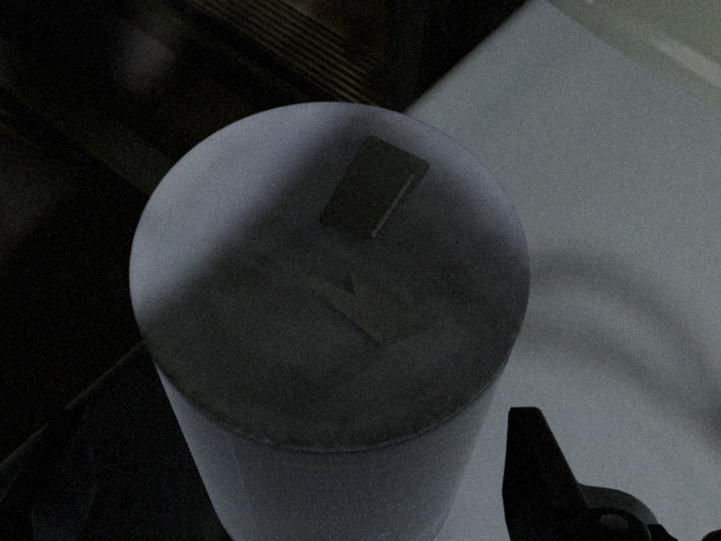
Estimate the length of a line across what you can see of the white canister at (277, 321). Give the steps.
Actual size ~ 7.9 cm
Opposite edges: (136, 321), (523, 321)
Apparent size = 523 - 136 = 387 px
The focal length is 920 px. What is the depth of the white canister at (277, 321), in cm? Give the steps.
Depth = focal length * actual size / apparent size = 920 * 7.9 / 387 = 18.8 cm
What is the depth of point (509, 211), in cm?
20.0
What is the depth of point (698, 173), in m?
0.374
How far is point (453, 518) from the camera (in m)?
0.301
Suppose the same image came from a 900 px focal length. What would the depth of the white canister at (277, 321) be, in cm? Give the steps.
Depth = focal length * actual size / apparent size = 900 * 7.9 / 387 = 18.4 cm
